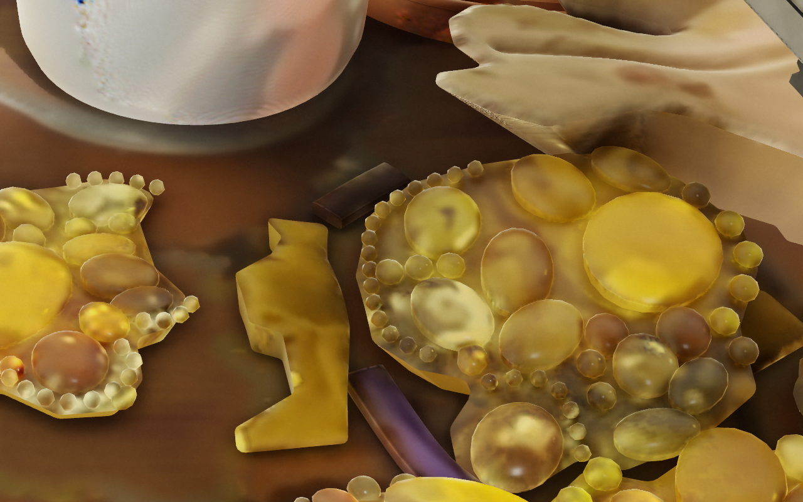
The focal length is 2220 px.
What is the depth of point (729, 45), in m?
0.450
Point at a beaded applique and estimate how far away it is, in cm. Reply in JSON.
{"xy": [86, 251], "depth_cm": 42.1}
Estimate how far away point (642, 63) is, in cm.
43.8
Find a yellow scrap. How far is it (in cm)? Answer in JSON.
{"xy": [306, 333], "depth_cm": 40.6}
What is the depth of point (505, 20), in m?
0.468
